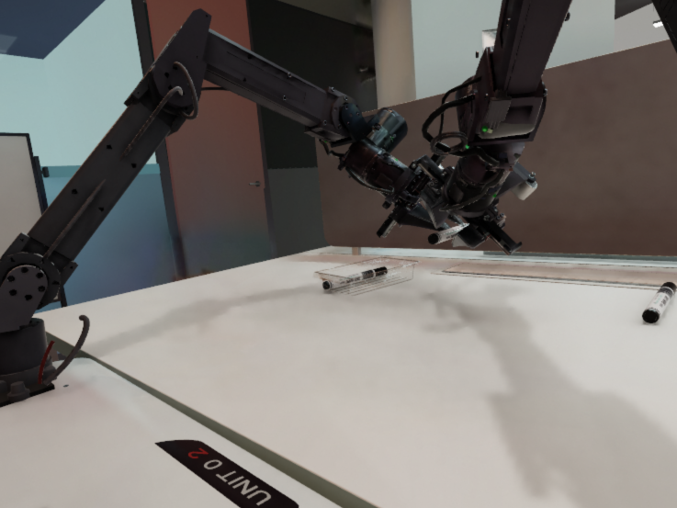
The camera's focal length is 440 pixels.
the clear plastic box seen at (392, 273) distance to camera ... 745 millimeters
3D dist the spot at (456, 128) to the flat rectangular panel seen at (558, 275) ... 355 millimeters
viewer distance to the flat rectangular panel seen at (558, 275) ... 728 millimeters
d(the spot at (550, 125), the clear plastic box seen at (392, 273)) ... 380 millimeters
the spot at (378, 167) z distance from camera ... 667 millimeters
